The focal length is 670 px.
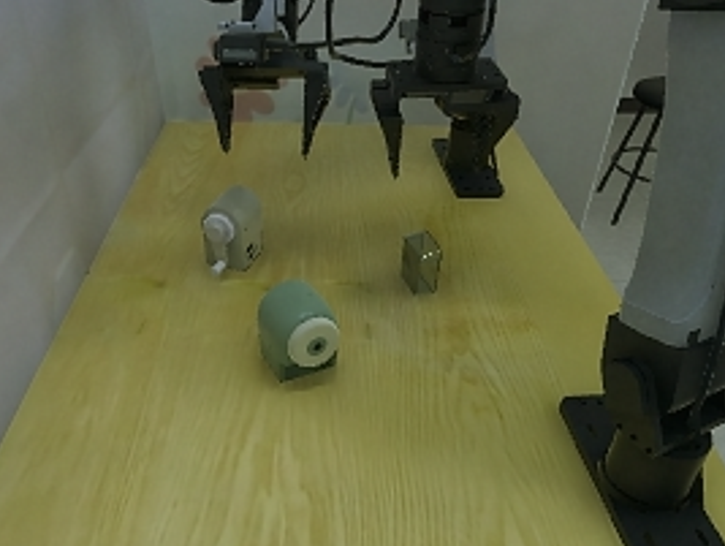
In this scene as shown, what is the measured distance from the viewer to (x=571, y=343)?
27.04 inches

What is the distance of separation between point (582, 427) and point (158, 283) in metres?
0.466

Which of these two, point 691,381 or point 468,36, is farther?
point 468,36

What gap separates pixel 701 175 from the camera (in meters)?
0.406

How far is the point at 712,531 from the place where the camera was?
19.01 inches

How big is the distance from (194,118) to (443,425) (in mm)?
799

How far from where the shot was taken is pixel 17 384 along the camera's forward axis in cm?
56.5

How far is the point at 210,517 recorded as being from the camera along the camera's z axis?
478 millimetres

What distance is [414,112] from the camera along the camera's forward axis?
119.3 cm

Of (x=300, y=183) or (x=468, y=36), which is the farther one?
(x=300, y=183)

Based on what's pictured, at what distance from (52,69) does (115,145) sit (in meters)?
0.201

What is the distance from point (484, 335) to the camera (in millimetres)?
691

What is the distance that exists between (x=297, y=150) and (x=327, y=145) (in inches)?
2.11

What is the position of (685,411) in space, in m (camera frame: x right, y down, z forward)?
(0.234, 0.103, 0.486)

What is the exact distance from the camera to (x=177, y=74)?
112.8cm

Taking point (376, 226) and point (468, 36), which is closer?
point (468, 36)

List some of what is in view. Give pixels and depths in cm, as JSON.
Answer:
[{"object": "white pencil sharpener", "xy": [234, 229], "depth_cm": 74.0}, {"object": "green pencil sharpener", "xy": [294, 316], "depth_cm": 57.7}]

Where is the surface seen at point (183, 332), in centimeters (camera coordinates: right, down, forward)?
(-18.3, 6.3, 66.8)
